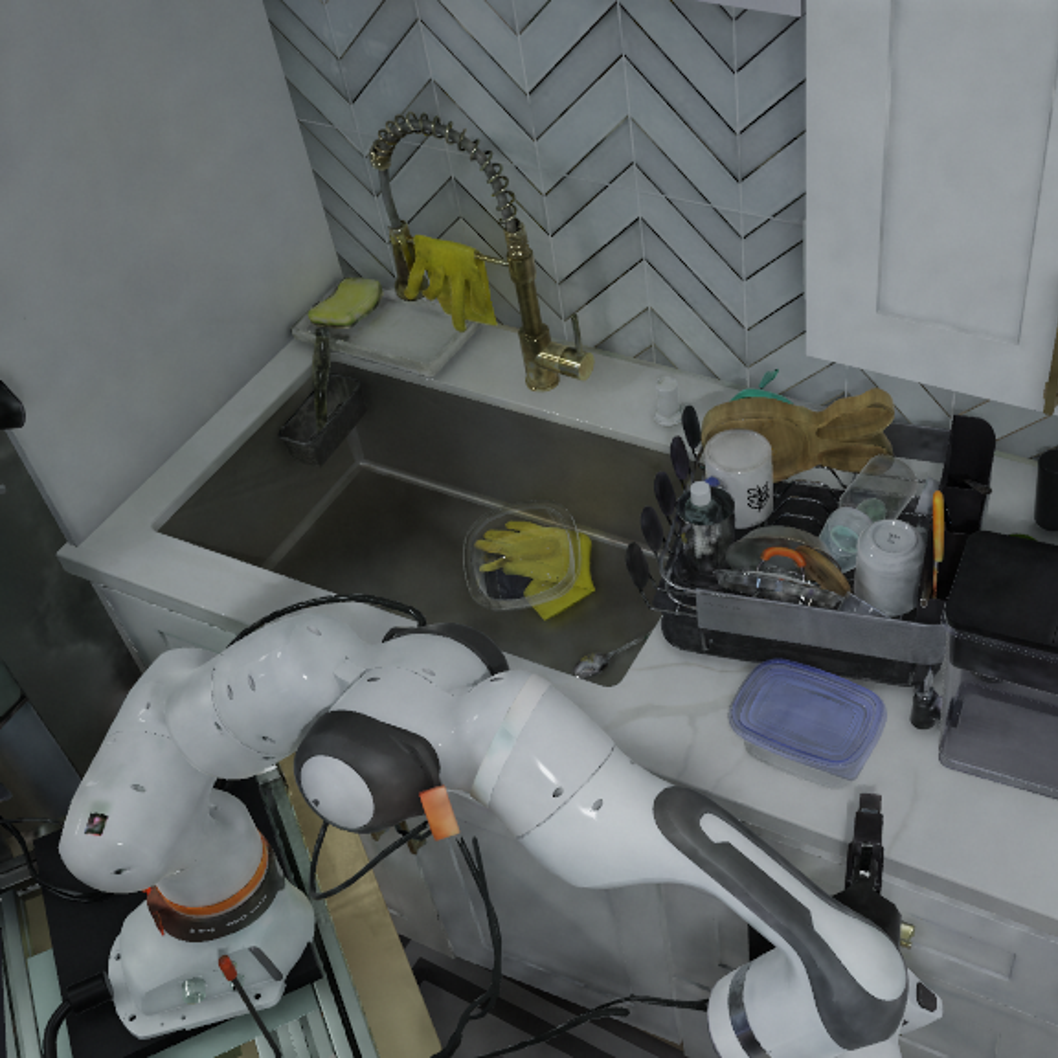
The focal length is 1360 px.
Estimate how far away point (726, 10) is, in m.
1.562
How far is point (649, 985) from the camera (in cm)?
200.0
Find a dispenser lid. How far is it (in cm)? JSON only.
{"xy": [1040, 601], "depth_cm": 132.5}
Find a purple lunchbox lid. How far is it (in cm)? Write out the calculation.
Location: (810, 731)
Edge pixels: (738, 687), (877, 743)
Size in pixels = √((877 − 738)² + (743 − 687)²) = 150 px
Real size ≈ 16.4 cm
Depth = focal length × real size ÷ size in pixels = 1360 × 16.4 ÷ 150 = 148.7 cm
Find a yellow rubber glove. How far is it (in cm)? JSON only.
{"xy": [463, 287], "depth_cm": 190.4}
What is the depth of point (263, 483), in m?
2.033
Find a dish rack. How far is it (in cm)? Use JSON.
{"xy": [965, 515], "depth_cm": 161.5}
